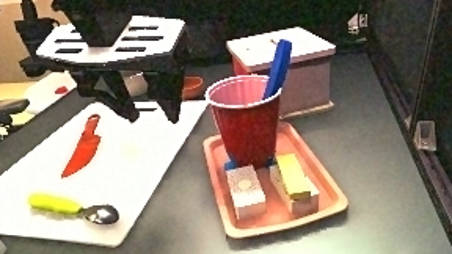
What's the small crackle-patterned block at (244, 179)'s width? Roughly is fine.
0.04 m
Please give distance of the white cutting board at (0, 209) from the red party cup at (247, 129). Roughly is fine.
0.36 m
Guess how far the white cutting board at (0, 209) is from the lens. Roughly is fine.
0.44 m
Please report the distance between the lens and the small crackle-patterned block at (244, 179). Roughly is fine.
0.40 m
